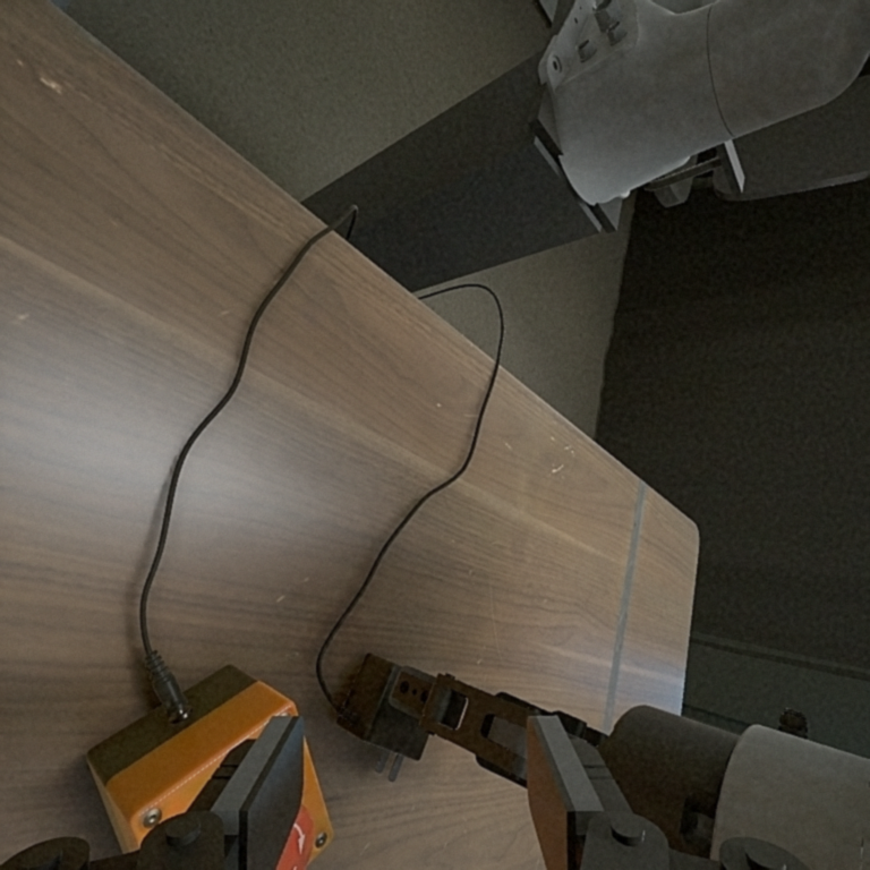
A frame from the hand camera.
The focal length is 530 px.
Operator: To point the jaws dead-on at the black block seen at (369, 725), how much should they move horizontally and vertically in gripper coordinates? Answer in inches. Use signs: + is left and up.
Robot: 1.3, -3.4
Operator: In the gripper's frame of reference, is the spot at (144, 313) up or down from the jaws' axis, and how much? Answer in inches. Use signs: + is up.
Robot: 5.6
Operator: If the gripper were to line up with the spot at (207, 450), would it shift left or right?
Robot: left
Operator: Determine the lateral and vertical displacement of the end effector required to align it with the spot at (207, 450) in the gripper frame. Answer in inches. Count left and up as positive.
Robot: 4.5, 3.0
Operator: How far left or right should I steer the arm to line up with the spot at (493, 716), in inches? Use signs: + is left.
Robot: -1.2
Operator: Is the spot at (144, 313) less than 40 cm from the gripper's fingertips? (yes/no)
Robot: Yes.
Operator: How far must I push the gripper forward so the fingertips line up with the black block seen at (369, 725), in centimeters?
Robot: 19.3
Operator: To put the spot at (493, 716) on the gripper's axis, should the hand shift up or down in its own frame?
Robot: down
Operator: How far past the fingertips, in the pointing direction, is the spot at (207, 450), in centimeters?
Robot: 15.2
